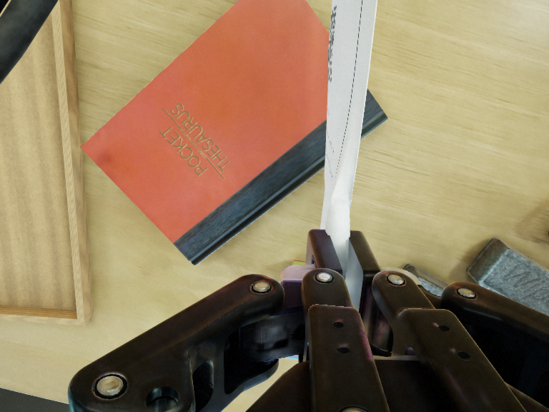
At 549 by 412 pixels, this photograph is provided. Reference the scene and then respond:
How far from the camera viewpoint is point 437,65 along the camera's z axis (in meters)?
0.424

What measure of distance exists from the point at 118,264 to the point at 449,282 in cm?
37.8

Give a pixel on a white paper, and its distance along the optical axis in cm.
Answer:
(342, 69), 19.8 cm

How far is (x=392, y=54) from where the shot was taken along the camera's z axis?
1.381ft

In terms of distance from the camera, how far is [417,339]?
0.095 meters

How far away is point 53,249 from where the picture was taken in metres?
0.483

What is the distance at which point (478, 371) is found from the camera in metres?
0.084

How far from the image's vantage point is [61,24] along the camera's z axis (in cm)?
39.1

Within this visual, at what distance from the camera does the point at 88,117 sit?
44.3 centimetres

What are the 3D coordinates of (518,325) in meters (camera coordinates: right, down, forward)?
(0.060, 0.029, 0.108)

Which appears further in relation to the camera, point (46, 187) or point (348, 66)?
point (46, 187)

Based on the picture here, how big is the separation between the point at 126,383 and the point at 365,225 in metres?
0.417

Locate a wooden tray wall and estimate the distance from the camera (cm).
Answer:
(66, 69), 40.6 cm

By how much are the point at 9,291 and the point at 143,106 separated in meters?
0.285

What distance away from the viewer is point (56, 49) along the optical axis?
39.8 centimetres

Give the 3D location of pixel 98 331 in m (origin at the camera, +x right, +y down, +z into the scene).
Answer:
(-0.212, 0.151, 0.528)

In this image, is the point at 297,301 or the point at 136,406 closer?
the point at 136,406

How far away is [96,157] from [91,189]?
0.244 feet

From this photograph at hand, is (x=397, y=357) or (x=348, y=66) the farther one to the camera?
(x=348, y=66)
